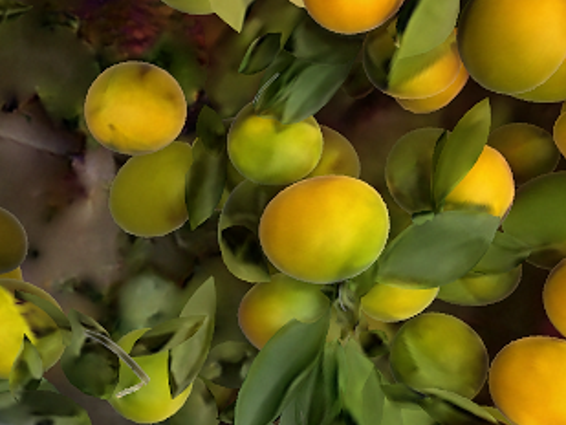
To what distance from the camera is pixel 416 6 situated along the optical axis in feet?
0.988

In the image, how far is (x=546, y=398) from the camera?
307 mm

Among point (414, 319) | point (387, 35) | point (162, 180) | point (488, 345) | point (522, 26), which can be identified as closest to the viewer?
point (522, 26)

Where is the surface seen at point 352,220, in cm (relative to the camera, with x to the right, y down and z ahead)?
(3.2, 0.4, 29.2)

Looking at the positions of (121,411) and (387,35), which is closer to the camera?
(387,35)

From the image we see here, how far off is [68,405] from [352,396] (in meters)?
0.145

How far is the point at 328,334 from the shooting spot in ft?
1.067

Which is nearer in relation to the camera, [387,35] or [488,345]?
[387,35]

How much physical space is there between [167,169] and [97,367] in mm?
114

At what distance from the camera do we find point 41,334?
29.8 cm

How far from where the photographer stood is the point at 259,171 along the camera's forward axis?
1.109 feet

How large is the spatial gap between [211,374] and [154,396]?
0.050 m

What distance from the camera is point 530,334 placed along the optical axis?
435 mm

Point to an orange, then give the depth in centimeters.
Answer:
[532, 367], 31.3 centimeters

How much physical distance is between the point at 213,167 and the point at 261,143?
0.145 feet

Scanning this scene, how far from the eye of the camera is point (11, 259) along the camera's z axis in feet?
0.992

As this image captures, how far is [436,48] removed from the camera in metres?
0.322

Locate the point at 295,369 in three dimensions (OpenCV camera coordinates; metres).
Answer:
(0.006, 0.077, 0.306)
